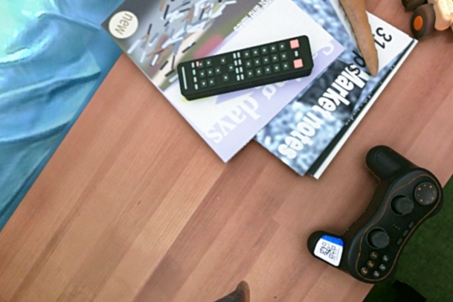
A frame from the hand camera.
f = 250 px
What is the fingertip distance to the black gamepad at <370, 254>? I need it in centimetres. 14.1 centimeters.
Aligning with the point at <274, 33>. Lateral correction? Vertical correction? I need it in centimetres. Left: 2.5 centimeters, up: 26.8 centimeters.
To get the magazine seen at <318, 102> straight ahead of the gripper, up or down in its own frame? Up.
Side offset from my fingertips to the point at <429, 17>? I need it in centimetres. Right: 14.6 centimeters.
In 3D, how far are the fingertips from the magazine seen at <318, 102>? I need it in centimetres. 23.8 centimeters.
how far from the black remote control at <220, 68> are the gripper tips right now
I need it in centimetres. 26.9 centimeters.
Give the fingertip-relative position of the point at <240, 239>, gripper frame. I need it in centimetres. Left: 7.1 centimeters, up: 0.9 centimeters, forward: 16.7 centimeters.
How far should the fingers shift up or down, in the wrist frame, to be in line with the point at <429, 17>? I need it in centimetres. Up: 26.2 centimeters.
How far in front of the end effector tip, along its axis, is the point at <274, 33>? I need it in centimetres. 14.7 centimeters.
